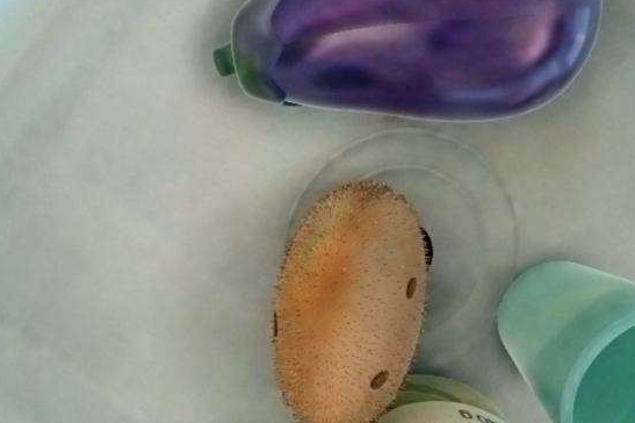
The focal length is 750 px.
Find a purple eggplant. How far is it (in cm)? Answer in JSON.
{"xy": [370, 29], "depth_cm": 14.0}
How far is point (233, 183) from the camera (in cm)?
18.1
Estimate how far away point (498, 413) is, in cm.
19.2
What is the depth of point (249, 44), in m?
0.15
